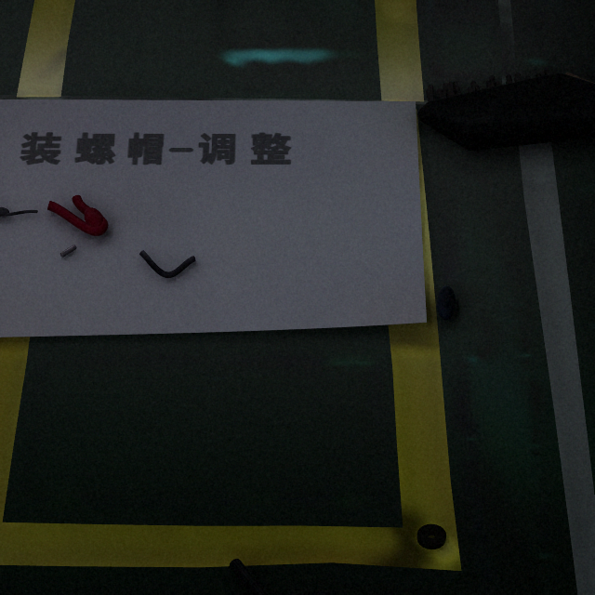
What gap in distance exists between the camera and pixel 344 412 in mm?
900

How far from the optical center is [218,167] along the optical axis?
1.006 meters

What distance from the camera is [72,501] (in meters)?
0.866

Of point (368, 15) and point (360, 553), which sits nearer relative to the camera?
point (360, 553)

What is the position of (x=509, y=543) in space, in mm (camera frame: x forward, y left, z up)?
(849, -78, -91)

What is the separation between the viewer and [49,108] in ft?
3.406

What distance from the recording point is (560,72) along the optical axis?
3.476ft

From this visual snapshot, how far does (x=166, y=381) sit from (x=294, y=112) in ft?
0.578

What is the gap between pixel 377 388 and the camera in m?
0.909

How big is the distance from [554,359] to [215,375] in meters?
0.136

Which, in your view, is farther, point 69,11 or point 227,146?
point 69,11

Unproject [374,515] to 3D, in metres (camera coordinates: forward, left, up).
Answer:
(0.860, -0.029, -0.081)

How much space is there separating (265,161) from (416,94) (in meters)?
0.085

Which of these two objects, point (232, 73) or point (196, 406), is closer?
point (196, 406)

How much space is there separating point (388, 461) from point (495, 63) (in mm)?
258

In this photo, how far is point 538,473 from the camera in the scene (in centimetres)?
87.5

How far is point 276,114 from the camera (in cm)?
103.4
